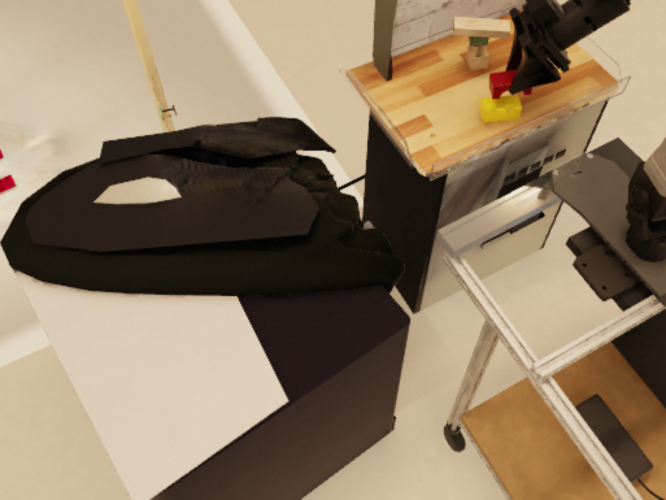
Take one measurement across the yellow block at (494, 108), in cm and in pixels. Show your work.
Real span ≈ 6.6 cm
Edge pixels: (479, 110), (521, 107)
Span in the image = √((521 - 479)² + (110 - 107)²) = 42 px
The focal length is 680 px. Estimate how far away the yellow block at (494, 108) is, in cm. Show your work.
Depth = focal length × real span / span in the image = 680 × 6.6 / 42 = 106.9 cm
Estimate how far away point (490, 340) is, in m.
0.94
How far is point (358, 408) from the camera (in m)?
1.08
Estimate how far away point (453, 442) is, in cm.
127.9
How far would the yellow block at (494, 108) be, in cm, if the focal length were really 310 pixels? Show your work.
Depth = focal length × real span / span in the image = 310 × 6.6 / 42 = 48.7 cm
